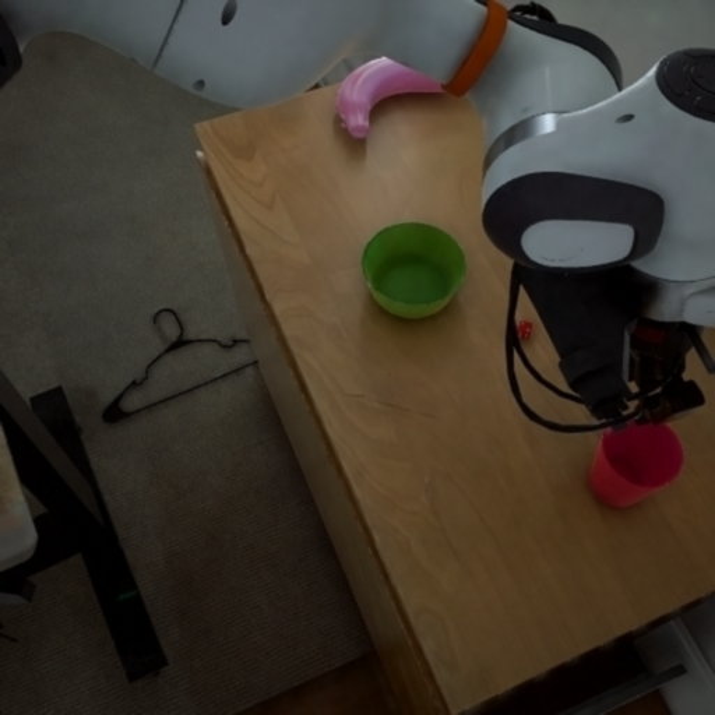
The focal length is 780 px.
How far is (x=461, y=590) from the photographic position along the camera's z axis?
0.763 meters

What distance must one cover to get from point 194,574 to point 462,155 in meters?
0.969

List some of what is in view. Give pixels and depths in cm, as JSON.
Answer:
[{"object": "black hanger", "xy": [115, 416], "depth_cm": 169.1}, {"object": "green bowl", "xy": [426, 275], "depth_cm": 94.3}]

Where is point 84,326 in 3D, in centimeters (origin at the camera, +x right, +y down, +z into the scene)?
(-63.4, -7.3, 180.8)

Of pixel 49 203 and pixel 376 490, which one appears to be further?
pixel 49 203

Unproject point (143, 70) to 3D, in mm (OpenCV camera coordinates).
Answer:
(-615, -823, 2233)

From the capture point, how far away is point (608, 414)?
1.771 feet

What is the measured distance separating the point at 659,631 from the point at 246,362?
0.997m

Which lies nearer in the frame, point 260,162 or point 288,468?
point 260,162

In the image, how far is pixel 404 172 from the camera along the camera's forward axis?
1027 mm

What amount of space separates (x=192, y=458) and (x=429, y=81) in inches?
37.26

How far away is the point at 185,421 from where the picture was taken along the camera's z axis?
169.4cm

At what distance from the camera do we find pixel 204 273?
1.889 metres

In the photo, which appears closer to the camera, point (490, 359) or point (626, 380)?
point (626, 380)

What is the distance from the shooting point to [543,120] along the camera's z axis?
492mm

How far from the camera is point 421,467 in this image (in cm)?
82.5

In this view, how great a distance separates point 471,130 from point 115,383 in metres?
1.034

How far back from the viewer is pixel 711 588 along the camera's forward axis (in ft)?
2.515
